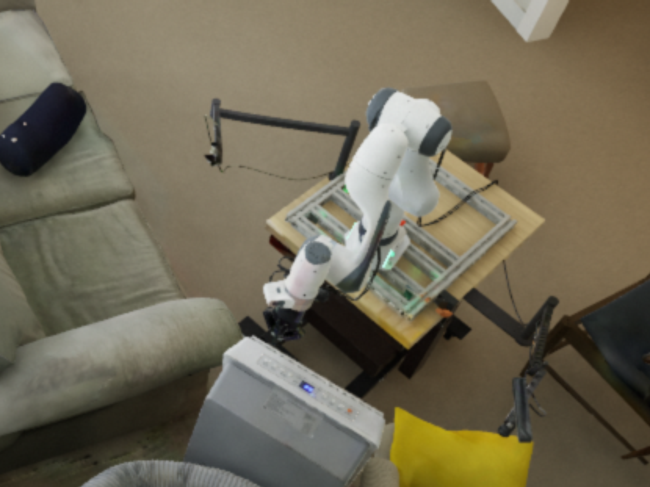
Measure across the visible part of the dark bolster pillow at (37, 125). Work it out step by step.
Actual span ≈ 18.6 cm
Edges: (24, 112), (61, 149)
Apparent span = √((61 − 24)² + (149 − 112)²) = 52 px
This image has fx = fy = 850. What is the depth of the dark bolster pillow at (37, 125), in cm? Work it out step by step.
Depth = focal length × actual span / apparent span = 850 × 18.6 / 52 = 304.0 cm
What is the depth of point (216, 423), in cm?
241.7
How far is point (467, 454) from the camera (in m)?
2.58
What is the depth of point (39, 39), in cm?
363.5
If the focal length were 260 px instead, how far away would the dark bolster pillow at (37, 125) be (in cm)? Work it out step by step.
Depth = focal length × actual span / apparent span = 260 × 18.6 / 52 = 93.0 cm
